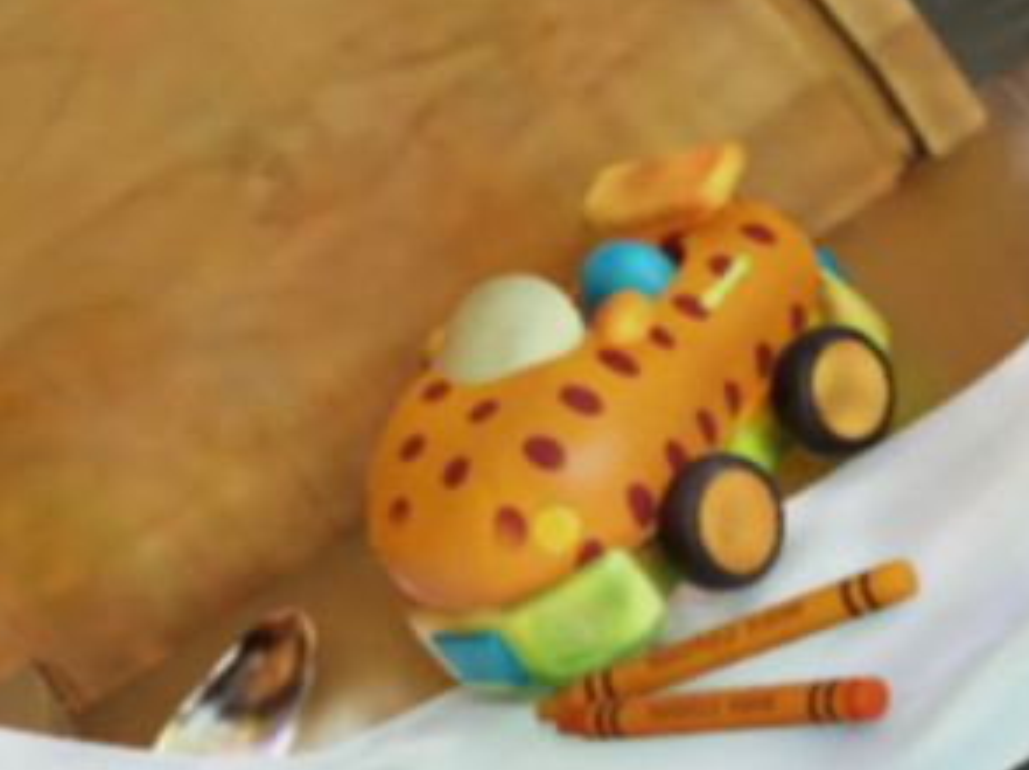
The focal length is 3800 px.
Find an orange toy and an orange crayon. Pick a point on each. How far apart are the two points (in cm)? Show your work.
Orange toy: pixel (631, 491), depth ≈ 76.4 cm
Orange crayon: pixel (789, 621), depth ≈ 73.6 cm
Gap across the image ≈ 3.9 cm
Depth gap = 76.4 − 73.6 = 2.8 cm
Total distance = √(gap across the image² + depth gap²) = √(3.9² + 2.8²) = 4.8 cm
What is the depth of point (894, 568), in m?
0.725
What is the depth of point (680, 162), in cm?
82.3
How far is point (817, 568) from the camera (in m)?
0.763
